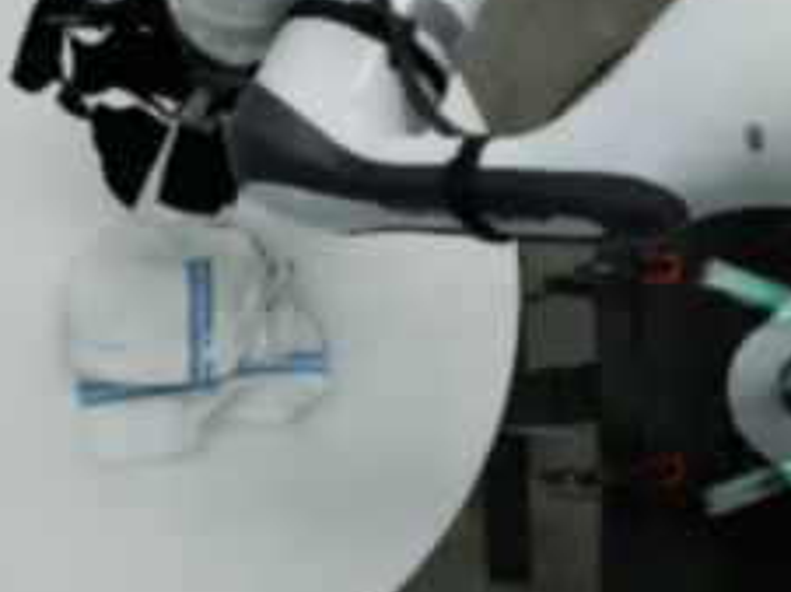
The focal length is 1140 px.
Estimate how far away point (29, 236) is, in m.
1.18
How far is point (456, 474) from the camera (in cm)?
123.4
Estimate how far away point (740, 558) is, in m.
1.15
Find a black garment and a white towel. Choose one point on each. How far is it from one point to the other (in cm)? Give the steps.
Black garment: at (134, 141), depth ≈ 96.2 cm
White towel: at (183, 327), depth ≈ 115.8 cm
Offset across the image ≈ 14.9 cm
Depth offset = 115.8 - 96.2 = 19.6 cm
Total distance = √(offset across the image² + depth offset²) = √(14.9² + 19.6²) = 24.6 cm
